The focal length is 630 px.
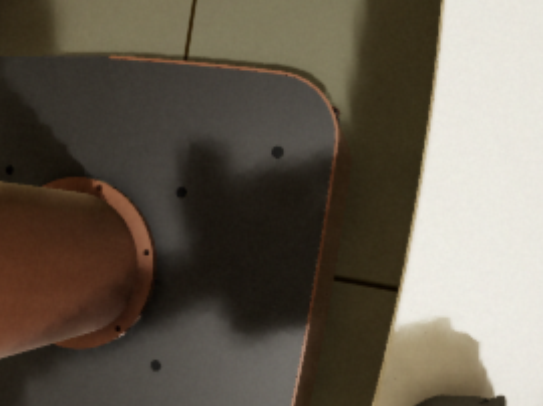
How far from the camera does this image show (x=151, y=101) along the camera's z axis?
2.186ft

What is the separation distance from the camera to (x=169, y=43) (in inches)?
38.16

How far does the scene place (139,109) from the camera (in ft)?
2.193

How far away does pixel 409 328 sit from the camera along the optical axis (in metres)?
0.172

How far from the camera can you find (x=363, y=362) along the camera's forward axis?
88.7cm

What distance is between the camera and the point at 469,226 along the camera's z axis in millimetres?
171

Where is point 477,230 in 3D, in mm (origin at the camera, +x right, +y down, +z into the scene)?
(58, 7, 170)

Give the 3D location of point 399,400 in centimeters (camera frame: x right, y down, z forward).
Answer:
(3.7, 5.5, 17.1)

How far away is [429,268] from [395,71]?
2.534ft

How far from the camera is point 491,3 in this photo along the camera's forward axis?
173 mm

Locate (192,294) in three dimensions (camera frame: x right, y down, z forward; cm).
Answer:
(-8.2, 9.5, 64.6)

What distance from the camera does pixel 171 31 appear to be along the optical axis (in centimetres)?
97.0

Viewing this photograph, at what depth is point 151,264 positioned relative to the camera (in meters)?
0.643
